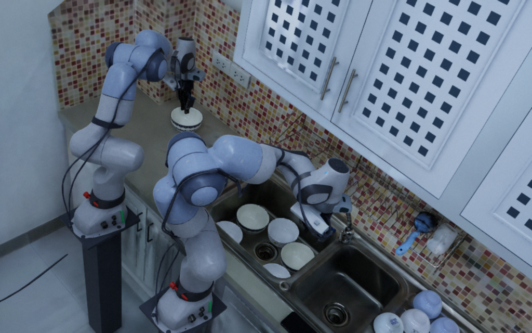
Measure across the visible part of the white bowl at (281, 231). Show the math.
True size ≈ 14.4 cm
Edge pixels: (268, 237), (296, 225)
Size in the image = √((296 − 268)² + (237 − 225)²) = 30 px
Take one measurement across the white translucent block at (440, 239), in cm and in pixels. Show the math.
True size ≈ 11.1 cm
Edge pixels: (432, 252), (451, 226)
Size in the image = √((451 − 432)² + (252 − 226)²) = 32 px
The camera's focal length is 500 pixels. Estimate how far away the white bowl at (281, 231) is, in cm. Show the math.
Distance from the camera = focal length × true size ÷ size in the image = 500 × 14.4 ÷ 30 = 240.0 cm
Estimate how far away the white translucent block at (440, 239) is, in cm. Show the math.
Distance from the camera = focal length × true size ÷ size in the image = 500 × 11.1 ÷ 32 = 173.4 cm
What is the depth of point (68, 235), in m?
2.823
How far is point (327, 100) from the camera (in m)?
1.571
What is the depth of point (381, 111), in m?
1.442
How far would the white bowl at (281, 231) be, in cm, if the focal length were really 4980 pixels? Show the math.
Distance from the camera = focal length × true size ÷ size in the image = 4980 × 14.4 ÷ 30 = 2390.4 cm
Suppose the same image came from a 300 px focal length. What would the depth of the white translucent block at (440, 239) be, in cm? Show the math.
Distance from the camera = focal length × true size ÷ size in the image = 300 × 11.1 ÷ 32 = 104.1 cm
